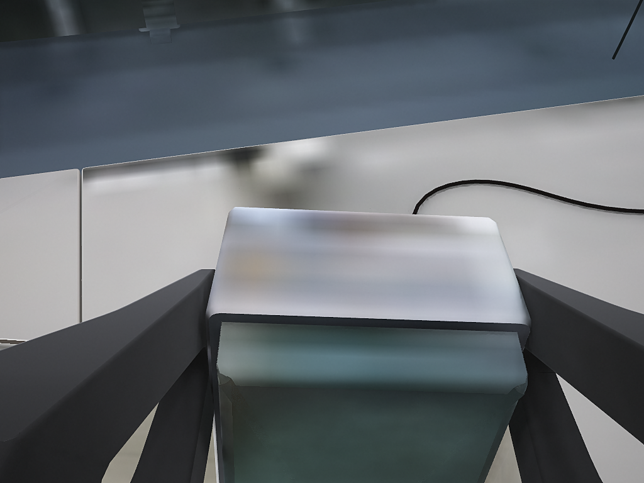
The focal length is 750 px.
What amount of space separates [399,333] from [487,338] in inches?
0.49

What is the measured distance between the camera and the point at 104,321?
8.6 centimetres

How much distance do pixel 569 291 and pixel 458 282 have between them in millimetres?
16

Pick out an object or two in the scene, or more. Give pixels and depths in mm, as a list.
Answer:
- long black cable (542, 193): 445 mm

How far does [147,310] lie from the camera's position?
91 mm

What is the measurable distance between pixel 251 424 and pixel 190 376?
0.014m

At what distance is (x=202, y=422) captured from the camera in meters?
0.112

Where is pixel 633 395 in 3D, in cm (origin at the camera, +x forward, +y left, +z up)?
(7.6, -3.2, -1.6)

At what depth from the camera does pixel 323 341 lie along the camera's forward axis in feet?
0.343

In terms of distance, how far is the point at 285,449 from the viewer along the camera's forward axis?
0.111m

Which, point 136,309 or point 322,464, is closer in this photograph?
point 136,309

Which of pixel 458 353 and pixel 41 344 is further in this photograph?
pixel 458 353

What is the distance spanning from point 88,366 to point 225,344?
1.41 inches

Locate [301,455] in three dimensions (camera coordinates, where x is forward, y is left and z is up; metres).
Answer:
(0.113, 0.003, -0.032)

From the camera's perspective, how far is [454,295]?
0.358 feet

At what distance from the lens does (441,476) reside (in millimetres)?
117

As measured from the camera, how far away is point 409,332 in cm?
10.7
